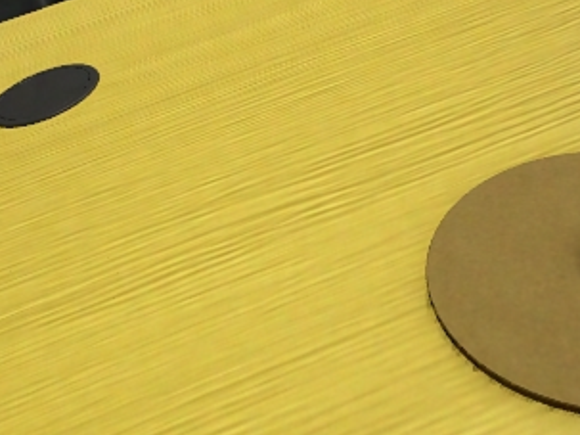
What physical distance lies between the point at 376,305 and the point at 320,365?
2.5 centimetres

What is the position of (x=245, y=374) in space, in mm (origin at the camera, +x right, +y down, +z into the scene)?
(-12, 45, 191)

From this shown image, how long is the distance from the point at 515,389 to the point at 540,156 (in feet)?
0.322

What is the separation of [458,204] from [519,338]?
0.058 meters

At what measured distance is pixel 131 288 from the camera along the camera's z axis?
0.762 feet

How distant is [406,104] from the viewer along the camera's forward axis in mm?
275

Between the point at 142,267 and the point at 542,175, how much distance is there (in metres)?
0.142

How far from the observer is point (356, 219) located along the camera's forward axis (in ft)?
0.750

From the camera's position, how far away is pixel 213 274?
22.7 cm

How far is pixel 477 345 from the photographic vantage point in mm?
173

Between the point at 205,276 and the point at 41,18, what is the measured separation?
0.325m

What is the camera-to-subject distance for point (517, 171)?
220mm

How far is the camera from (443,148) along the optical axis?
246 mm

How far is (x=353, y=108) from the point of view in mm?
284

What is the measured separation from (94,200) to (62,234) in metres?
0.021

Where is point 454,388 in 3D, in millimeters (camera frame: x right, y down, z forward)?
(43, 44, 169)

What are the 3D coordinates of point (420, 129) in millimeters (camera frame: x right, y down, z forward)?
(52, -35, 259)

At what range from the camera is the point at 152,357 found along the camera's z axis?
0.675ft
